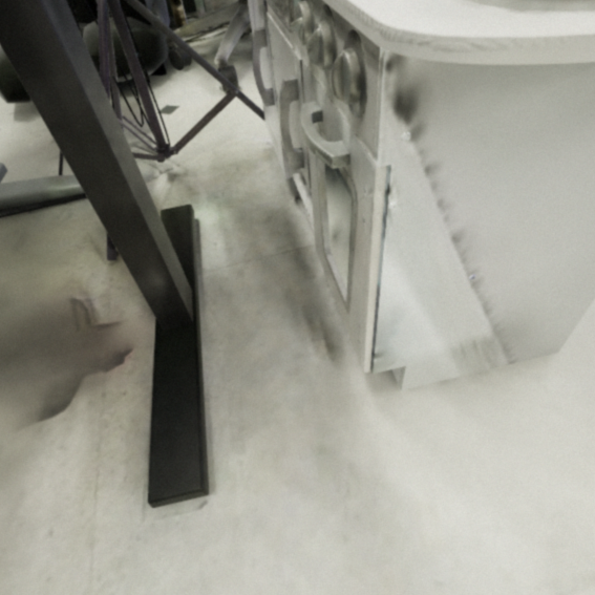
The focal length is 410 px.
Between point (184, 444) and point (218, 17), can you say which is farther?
point (218, 17)

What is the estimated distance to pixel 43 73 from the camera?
14.53 inches

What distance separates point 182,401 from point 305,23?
1.528 ft

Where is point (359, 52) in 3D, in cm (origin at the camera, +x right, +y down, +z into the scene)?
(4.4, -17.2, 29.3)

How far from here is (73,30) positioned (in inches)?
15.63

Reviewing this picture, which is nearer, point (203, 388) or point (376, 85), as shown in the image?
point (376, 85)

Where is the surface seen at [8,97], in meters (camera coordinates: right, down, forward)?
(-0.932, -0.645, 1.308)

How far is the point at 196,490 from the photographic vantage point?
0.471m

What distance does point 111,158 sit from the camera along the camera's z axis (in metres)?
0.436

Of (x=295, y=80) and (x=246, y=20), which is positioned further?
(x=246, y=20)

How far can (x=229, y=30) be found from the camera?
1377 millimetres

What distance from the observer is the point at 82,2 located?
143.5 centimetres

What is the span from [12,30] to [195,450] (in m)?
0.461

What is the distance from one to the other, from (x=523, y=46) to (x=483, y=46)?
0.018 metres

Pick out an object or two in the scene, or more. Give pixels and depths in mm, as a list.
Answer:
- toy oven door (341, 241): 519 mm
- stove knob (346, 90): 312 mm
- cabinet door (294, 99): 538 mm

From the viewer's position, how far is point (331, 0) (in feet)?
1.036

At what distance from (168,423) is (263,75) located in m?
0.703

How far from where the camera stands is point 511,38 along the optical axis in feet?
0.669
